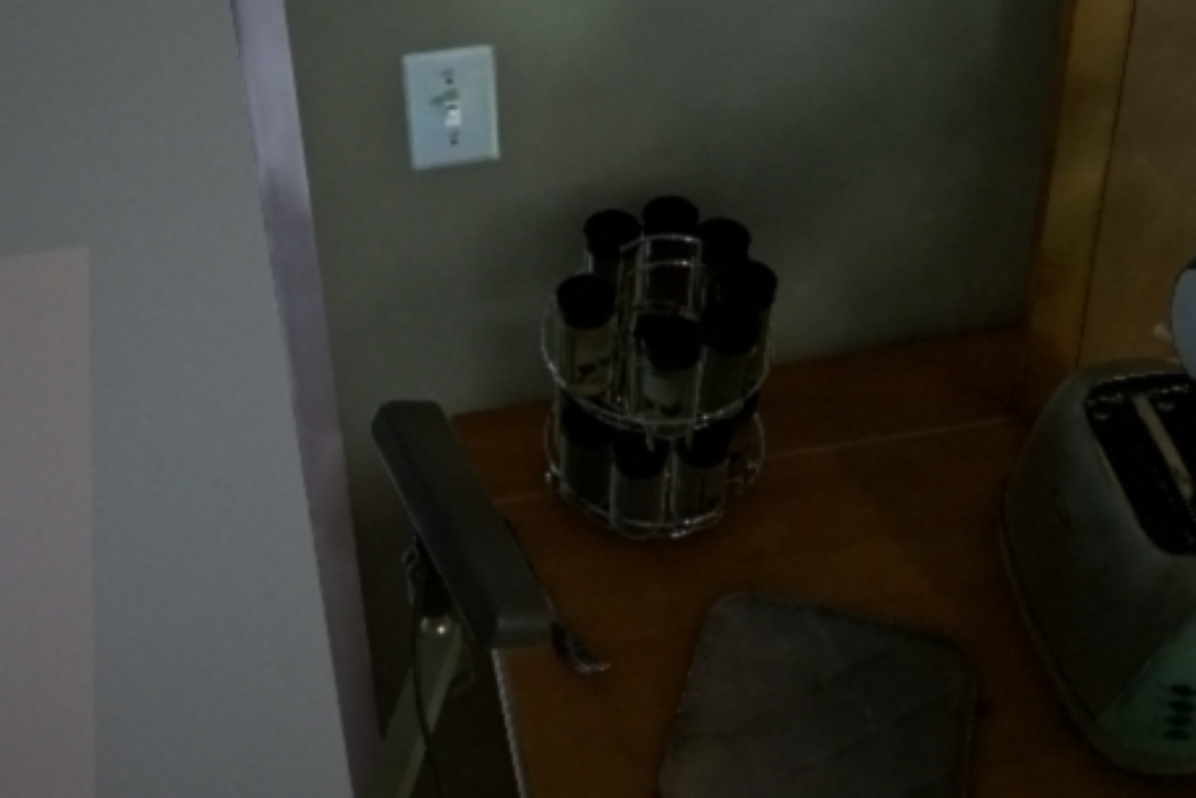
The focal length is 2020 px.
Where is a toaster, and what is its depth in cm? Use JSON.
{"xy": [1087, 550], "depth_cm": 140.9}
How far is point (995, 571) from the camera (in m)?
1.578
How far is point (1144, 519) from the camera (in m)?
1.484
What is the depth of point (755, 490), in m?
1.648
